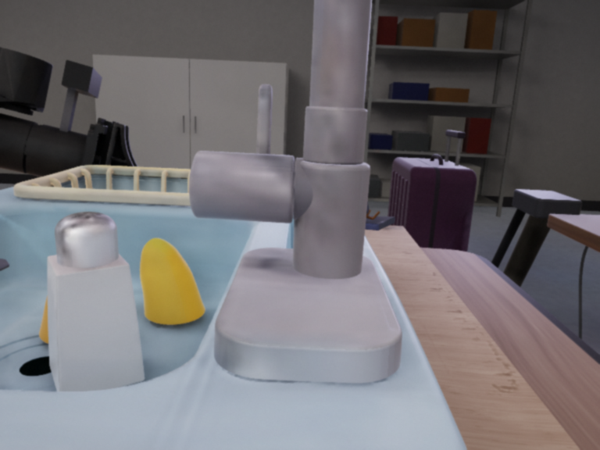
**How far into the scene is the spot at pixel (348,353), counting from the camera?**
12.2 cm

**How far is the yellow dish rack at (35,187) from where the picture was taken?**
32.3 cm

**How far does the gray faucet spout at (339,27) sit from the salt shaker at (76,272)?**
13.7 cm

**Is distance camera to the yellow toy food at (164,287) smaller than 70 cm? Yes or no?**
yes

